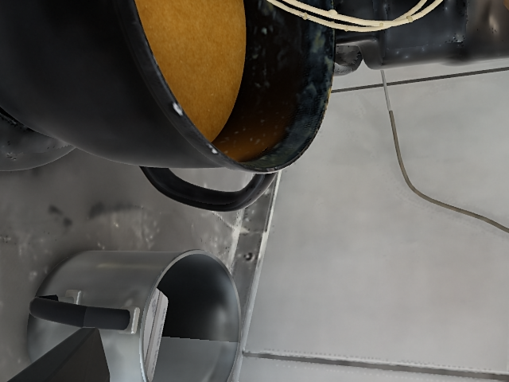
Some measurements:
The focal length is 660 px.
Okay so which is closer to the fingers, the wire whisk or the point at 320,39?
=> the wire whisk
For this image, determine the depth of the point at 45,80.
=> 0.34 m
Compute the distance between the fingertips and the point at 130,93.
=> 0.23 m
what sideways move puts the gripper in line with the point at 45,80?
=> left: 0.14 m
